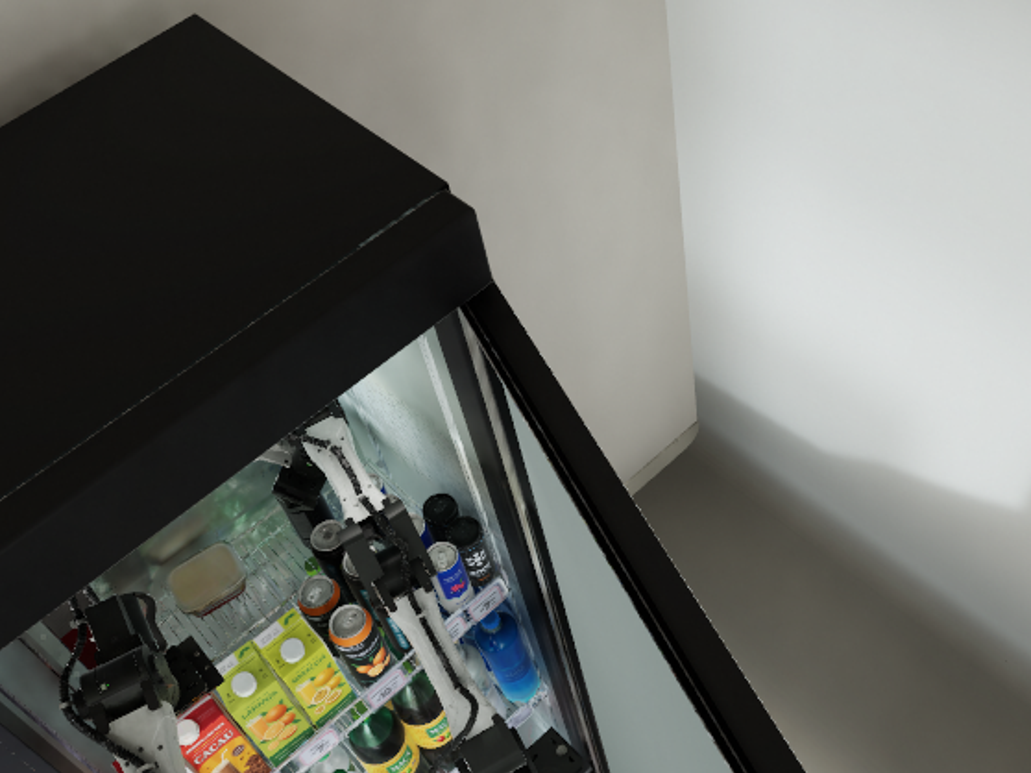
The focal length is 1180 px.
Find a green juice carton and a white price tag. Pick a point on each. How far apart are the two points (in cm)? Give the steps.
Green juice carton: at (316, 698), depth ≈ 167.2 cm
White price tag: at (383, 687), depth ≈ 174.3 cm
Offset in the image plane ≈ 8.6 cm
Depth offset = 174.3 − 167.2 = 7.1 cm
Straight-line distance = √(offset in the image plane² + depth offset²) = √(8.6² + 7.1²) = 11.2 cm
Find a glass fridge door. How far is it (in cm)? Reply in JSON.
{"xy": [680, 698], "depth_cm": 113.1}
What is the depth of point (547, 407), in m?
1.166
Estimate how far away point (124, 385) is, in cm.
111.5
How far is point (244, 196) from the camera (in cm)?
126.5
